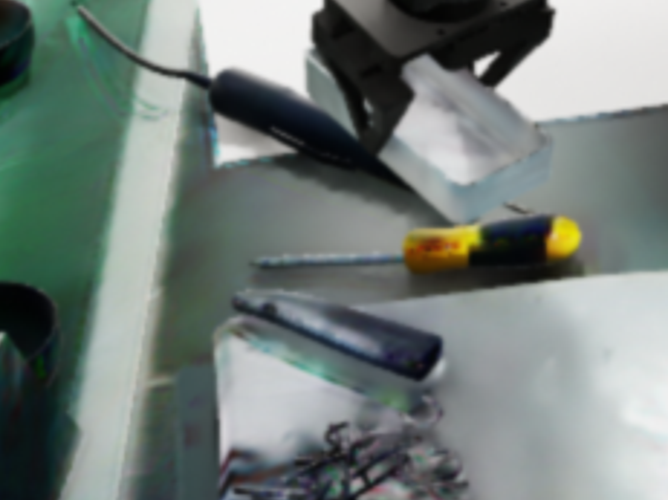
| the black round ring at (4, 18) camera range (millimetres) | 1349 |
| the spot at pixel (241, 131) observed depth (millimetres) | 1212 |
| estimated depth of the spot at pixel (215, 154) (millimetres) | 1197 |
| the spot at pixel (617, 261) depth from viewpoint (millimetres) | 1069 |
